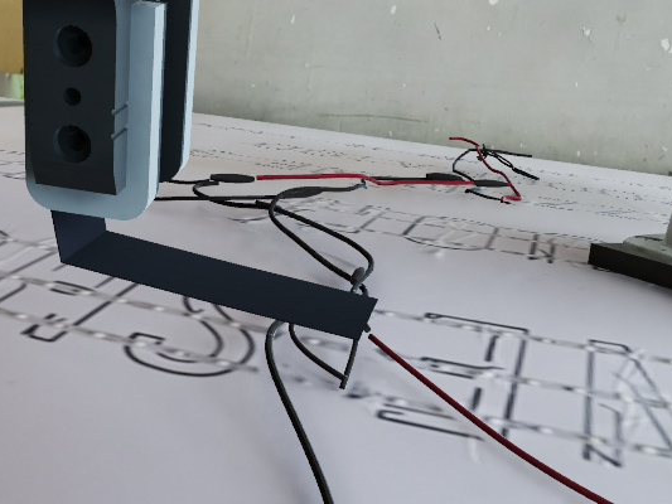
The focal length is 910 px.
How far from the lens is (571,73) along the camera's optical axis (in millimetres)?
1358

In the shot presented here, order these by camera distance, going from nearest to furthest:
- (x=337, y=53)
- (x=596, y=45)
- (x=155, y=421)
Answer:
(x=155, y=421) → (x=596, y=45) → (x=337, y=53)

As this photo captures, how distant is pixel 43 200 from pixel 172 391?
174 millimetres

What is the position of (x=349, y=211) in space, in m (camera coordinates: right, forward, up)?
(0.009, 0.592, 0.027)

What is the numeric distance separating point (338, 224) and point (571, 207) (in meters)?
0.291

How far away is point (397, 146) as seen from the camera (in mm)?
1237

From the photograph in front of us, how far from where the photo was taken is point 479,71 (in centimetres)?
139.3

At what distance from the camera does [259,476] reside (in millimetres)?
281

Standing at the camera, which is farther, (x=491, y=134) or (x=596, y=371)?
(x=491, y=134)

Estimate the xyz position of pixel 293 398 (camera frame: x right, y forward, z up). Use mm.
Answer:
(-15, 329, -53)

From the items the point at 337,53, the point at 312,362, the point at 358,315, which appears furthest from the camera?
the point at 337,53

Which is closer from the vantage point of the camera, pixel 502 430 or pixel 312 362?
pixel 502 430

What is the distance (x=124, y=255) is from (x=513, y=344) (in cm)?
24.6

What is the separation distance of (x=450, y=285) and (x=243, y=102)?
1105 mm

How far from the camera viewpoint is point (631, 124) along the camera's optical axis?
134.8 cm

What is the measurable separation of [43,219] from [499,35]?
1024 millimetres

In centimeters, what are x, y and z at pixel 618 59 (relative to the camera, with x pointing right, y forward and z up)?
(41.5, 133.7, 28.3)

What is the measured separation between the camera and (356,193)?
0.681 metres

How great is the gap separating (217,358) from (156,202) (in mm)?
223

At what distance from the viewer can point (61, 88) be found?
0.476ft

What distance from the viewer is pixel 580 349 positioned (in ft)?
1.270

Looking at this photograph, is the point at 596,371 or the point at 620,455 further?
the point at 596,371

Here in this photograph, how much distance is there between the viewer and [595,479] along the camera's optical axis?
295 mm
